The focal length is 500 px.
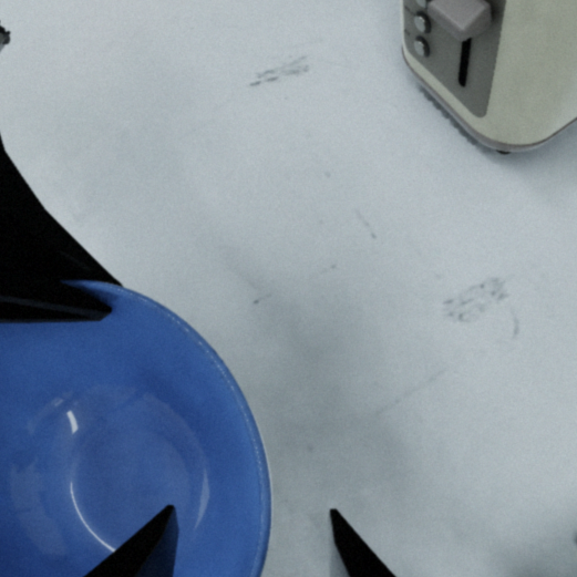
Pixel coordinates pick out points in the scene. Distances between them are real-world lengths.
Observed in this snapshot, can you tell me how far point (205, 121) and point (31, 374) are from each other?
260 millimetres

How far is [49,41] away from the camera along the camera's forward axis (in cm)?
45.9

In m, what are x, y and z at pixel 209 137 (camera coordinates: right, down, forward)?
(-0.061, -0.115, 0.365)

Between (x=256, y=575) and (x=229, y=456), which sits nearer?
(x=256, y=575)

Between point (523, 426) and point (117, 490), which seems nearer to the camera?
point (117, 490)

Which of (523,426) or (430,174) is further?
(430,174)

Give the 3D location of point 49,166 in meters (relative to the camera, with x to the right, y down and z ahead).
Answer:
(-0.209, -0.098, 0.388)

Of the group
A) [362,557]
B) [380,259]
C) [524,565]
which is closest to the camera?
[362,557]

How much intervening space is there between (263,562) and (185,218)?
26.8cm

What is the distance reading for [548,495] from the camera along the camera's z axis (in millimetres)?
241

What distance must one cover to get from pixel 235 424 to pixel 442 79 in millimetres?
247

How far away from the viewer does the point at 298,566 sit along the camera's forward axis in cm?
25.5

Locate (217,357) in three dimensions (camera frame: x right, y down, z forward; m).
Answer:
(-0.019, 0.019, 0.134)

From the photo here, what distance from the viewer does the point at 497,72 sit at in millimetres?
234

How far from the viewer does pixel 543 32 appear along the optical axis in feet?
0.634

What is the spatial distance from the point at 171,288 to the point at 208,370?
18.3cm

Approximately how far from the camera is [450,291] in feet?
0.958

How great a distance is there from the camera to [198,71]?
39.4 centimetres

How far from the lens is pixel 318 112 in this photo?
355 mm

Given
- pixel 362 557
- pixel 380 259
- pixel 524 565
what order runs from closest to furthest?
pixel 362 557 < pixel 524 565 < pixel 380 259

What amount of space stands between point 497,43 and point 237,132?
0.683 ft

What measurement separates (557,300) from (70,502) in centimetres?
27.9

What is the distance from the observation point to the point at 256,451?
0.404 feet
